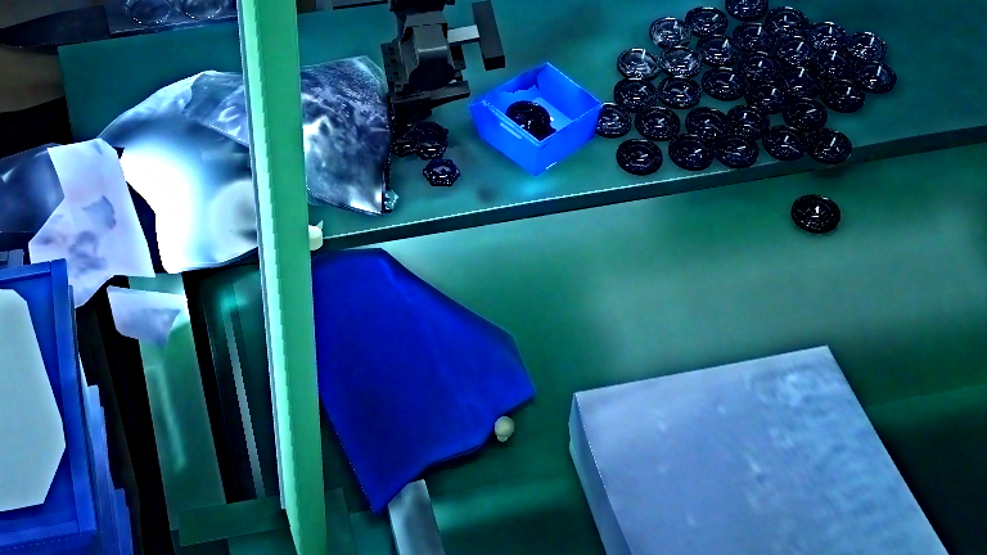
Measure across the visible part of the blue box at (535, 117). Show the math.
Actual size ≈ 14.1 cm
Edge pixels: (493, 146), (581, 87)
Size in pixels = sqrt((581 - 493)^2 + (146 - 87)^2) = 106 px
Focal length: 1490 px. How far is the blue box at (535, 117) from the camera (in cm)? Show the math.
Distance = focal length * actual size / size in pixels = 1490 * 14.1 / 106 = 198.2 cm
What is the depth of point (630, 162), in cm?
196.9
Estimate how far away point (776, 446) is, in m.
1.607
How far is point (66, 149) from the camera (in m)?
1.791
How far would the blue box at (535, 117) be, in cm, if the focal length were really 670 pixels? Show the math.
Distance = focal length * actual size / size in pixels = 670 * 14.1 / 106 = 89.1 cm
